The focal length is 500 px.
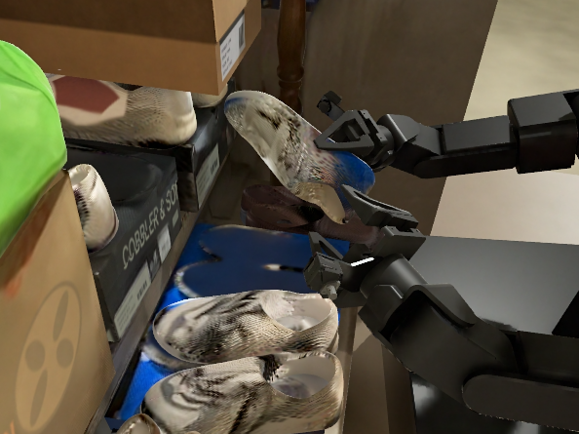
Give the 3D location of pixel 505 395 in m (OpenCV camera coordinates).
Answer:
(0.184, 0.152, 0.423)

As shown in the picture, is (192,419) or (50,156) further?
(192,419)

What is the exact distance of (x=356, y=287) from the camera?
0.50 meters

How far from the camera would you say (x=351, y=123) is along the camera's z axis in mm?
694

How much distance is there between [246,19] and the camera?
2.095 ft

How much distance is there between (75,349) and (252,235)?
0.42 meters

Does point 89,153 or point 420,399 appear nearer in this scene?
point 89,153

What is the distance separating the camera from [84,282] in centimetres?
41.7

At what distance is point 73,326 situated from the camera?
41.4 cm

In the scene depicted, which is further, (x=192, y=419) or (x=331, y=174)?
(x=331, y=174)

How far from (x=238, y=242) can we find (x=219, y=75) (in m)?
0.32

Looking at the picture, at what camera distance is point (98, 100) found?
619mm

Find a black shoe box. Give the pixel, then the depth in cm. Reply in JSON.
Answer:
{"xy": [167, 233], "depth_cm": 64.8}

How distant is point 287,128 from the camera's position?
0.66 meters

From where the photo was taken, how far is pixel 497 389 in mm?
423

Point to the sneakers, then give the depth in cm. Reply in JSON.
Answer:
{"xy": [299, 379], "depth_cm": 60.7}

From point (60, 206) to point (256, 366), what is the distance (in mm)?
291

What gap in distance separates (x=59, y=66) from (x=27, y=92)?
316 millimetres

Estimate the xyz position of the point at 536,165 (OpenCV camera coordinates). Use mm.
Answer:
(369, -77, 740)
